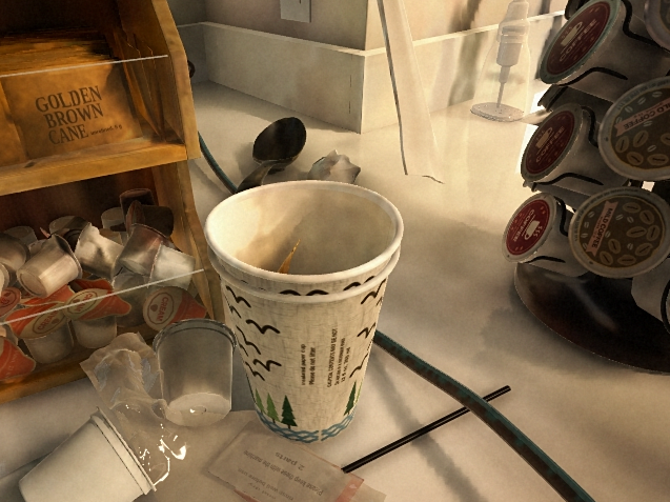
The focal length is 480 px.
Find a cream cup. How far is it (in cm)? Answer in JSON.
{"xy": [102, 260], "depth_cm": 33.1}
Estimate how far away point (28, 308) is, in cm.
31.5
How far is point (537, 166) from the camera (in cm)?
29.5
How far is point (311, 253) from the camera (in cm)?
27.1
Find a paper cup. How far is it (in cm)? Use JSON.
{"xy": [359, 251], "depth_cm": 25.4}
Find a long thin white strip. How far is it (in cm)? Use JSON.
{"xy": [414, 160], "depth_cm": 7.2}
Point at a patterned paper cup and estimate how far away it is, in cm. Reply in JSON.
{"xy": [309, 335], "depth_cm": 20.4}
